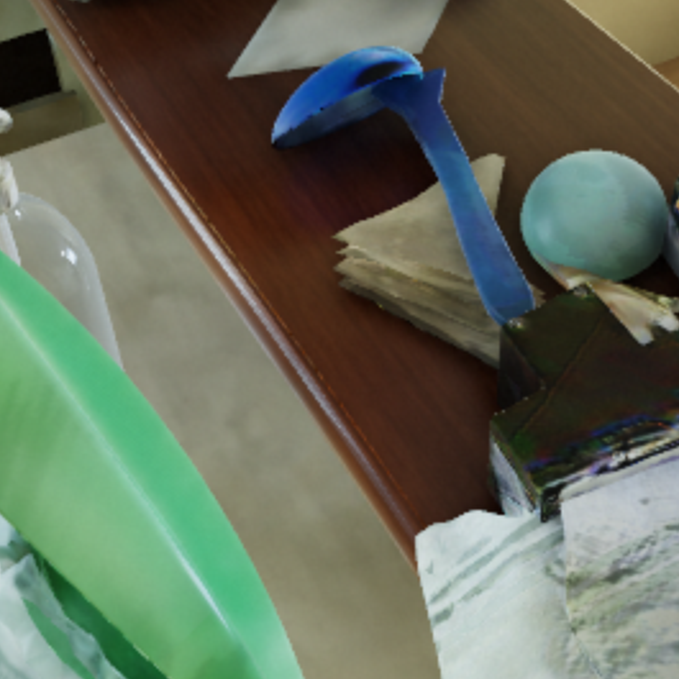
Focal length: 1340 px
Prompt: What is the depth separation between pixel (73,554) and pixel (21,298), the farther of the two, in centimetres? Answer in JSON.
Response: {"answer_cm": 6.6}

Prompt: How far does the green lid located at (172,580) lie from the point of view of this shot, in centimetres? Answer in JSON.
Response: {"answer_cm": 24.0}

Prompt: Determine whether the black box located at (575,439) is positioned farther from the camera than the blue utensil located at (411,90). Answer in JSON.
Response: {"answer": false}

Prompt: What's the distance from my viewpoint to pixel (67,126), in centimetres? Answer in JSON.
Response: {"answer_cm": 142.8}

Prompt: What's the depth to pixel (406,24), in centimetres? Answer in JSON.
Response: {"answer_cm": 79.8}

Prompt: Camera-to-pixel (462,131) range, in centimetres? Answer in JSON.
Response: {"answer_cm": 72.6}

Prompt: Estimate the distance between the camera and pixel (411,411). (in centimetres) Answer in JSON.
Response: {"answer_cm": 59.1}

